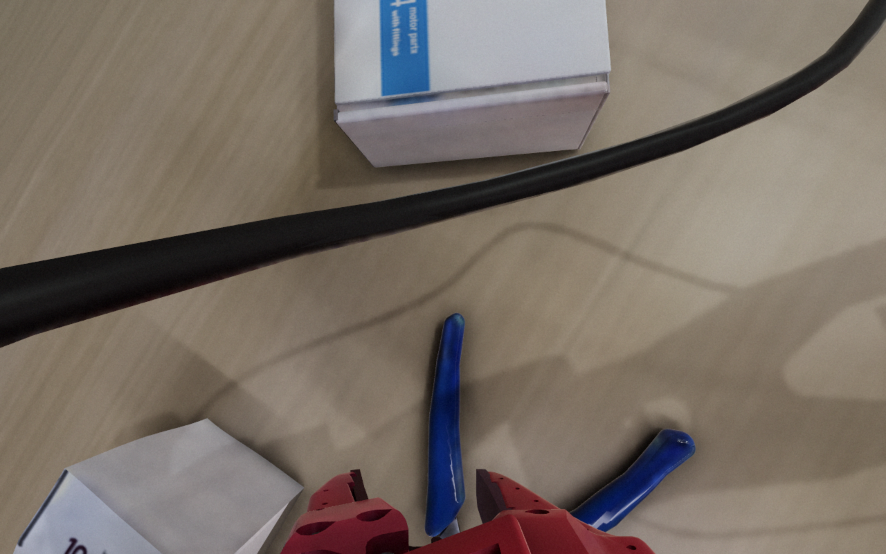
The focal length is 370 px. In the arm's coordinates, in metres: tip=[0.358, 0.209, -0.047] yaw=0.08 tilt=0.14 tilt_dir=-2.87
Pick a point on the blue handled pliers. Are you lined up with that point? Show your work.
Blue handled pliers: at (445, 453)
Spot straight below the gripper: (446, 465)
Gap right in the picture ≈ -0.001 m
Gap up in the picture ≈ 0.005 m
Picture right, in the arm's axes = (cos(yaw), sin(yaw)) = (cos(0.08), sin(0.08)) = (0.997, 0.080)
Picture up, in the arm's axes = (-sin(yaw), cos(yaw)) = (-0.080, 0.997)
Move = gap right * picture right + gap up * picture up = -0.001 * (0.997, 0.080) + 0.005 * (-0.080, 0.997) = (-0.001, 0.005) m
Goal = tip + move = (0.358, 0.209) + (-0.001, 0.005) = (0.357, 0.214) m
Distance to move = sqrt((-0.001)^2 + 0.005^2) = 0.005 m
Lined up (within 0.02 m)? 0.005 < 0.02, so yes
